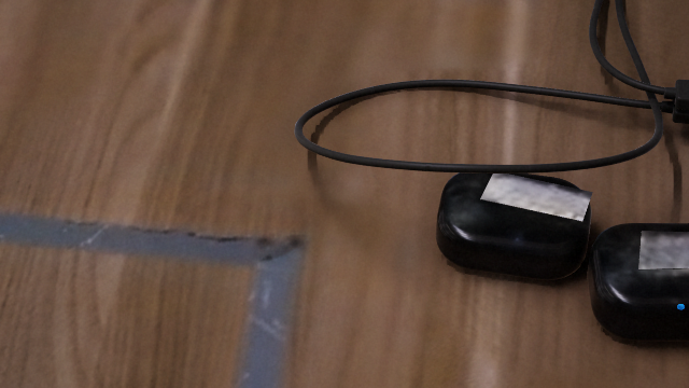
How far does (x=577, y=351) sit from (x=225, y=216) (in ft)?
0.593

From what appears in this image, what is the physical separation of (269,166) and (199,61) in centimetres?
8.6

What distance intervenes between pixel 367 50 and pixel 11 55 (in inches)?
7.28

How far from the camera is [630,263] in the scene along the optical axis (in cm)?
86.0

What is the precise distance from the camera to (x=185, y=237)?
902mm

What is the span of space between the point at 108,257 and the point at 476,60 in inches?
9.04

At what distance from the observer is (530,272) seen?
2.884 feet

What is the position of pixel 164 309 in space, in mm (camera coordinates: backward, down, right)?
(-869, 53, -82)

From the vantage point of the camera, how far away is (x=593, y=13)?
100.5cm

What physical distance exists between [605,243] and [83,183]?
0.253 metres

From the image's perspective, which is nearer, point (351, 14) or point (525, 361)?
point (525, 361)

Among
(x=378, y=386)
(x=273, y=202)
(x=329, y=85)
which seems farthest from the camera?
(x=329, y=85)

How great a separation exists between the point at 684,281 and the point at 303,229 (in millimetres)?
181

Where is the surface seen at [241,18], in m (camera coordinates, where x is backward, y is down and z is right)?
(-1.018, -0.093, -0.055)

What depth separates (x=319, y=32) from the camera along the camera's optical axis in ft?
3.316

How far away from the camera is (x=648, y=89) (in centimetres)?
94.5

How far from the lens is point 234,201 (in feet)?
3.018

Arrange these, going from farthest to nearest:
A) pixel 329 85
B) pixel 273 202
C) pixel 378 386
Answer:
pixel 329 85 > pixel 273 202 > pixel 378 386

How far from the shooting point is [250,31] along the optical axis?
3.314 ft

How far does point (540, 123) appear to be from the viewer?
0.964 metres

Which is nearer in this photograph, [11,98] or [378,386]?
[378,386]

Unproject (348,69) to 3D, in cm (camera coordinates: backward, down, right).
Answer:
(-99.0, -6.4, 0.2)

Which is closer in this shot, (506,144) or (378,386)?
(378,386)
